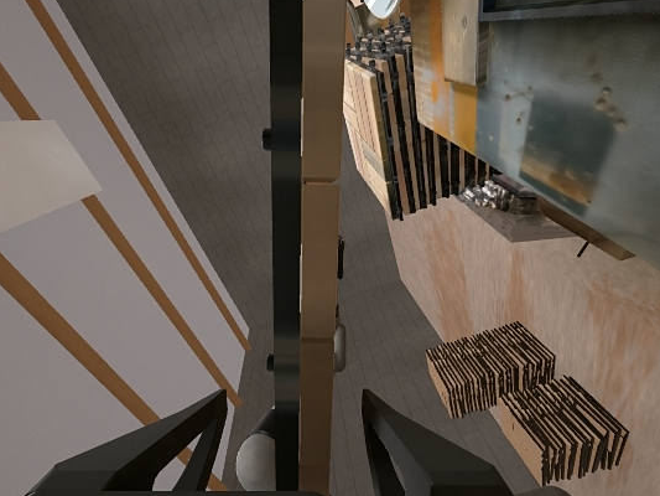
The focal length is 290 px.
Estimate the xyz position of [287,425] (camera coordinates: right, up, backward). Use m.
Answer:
(-0.016, -0.065, -0.103)

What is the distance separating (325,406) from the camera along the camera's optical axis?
10.2cm

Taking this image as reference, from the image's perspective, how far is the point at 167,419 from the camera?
0.316 ft

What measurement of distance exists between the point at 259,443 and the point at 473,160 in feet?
2.06

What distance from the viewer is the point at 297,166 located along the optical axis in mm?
87

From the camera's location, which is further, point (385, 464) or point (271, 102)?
point (385, 464)

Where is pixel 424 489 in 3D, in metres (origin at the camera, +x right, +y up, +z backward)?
(0.022, -0.058, -0.069)

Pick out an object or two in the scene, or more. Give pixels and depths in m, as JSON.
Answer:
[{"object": "light wooden board", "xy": [473, 45], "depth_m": 0.289}]

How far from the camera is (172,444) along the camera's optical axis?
8.8 centimetres

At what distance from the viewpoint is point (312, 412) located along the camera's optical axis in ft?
0.34

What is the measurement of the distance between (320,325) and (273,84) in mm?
75

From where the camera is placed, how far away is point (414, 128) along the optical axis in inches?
21.31

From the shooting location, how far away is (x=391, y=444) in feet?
0.30

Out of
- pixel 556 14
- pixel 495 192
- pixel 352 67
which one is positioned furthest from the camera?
pixel 495 192

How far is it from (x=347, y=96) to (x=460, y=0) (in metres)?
0.42

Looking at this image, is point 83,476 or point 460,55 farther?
point 460,55

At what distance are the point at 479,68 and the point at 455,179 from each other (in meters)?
0.34

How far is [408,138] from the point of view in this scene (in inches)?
21.98
